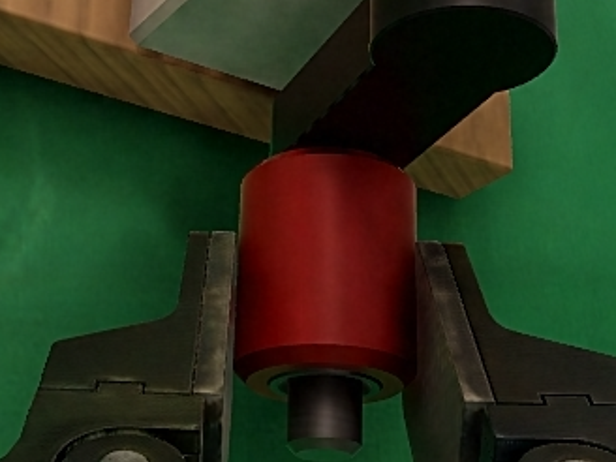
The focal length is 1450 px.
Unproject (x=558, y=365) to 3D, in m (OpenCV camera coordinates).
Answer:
(0.023, 0.012, 0.135)

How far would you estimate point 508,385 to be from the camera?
0.430 ft

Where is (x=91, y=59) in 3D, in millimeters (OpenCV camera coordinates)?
(-27, -21, 178)

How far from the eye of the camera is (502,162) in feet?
0.677

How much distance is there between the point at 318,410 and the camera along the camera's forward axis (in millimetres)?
153

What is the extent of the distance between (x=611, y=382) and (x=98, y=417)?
1.82 inches

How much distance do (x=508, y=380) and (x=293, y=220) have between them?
0.033m

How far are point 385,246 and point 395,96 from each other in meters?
0.017

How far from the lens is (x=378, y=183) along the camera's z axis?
0.516 feet

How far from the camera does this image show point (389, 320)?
15.3 cm

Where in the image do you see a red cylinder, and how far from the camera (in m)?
(314, 280), 0.152 m

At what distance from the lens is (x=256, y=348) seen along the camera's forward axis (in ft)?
0.499

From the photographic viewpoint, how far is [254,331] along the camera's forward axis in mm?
153

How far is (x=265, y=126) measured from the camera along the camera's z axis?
7.67 inches
